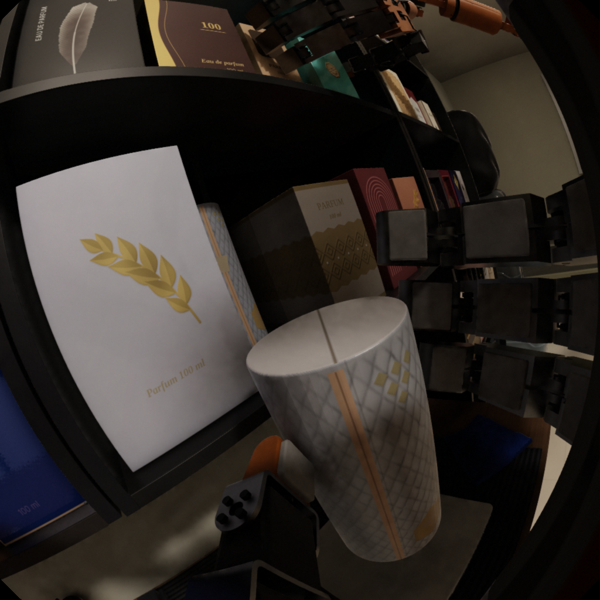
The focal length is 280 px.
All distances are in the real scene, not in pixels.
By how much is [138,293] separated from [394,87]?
2.371 ft

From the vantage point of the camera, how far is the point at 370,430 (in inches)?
4.10

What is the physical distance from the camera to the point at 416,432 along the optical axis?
0.115 meters

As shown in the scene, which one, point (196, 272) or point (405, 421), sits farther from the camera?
point (196, 272)

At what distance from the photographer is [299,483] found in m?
0.096

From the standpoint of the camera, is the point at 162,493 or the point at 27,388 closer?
the point at 27,388

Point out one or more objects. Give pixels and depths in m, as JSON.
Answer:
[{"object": "white box", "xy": [118, 218], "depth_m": 0.153}, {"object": "white round container", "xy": [361, 378], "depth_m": 0.100}, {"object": "blue cloth", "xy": [501, 444], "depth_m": 0.365}]

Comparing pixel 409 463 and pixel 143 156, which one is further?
pixel 143 156

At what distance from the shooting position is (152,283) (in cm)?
16.8

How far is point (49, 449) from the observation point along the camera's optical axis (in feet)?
0.306

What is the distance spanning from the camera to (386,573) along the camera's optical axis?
0.237 metres

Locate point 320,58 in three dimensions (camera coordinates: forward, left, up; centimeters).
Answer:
(31.5, -3.0, 36.3)

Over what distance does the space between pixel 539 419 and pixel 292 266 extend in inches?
21.60

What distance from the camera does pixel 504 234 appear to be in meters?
0.101

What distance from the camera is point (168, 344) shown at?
0.563ft

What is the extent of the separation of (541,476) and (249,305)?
52.6 centimetres

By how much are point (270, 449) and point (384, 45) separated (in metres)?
0.560

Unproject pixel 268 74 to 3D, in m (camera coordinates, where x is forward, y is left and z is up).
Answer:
(0.272, 0.039, 0.280)
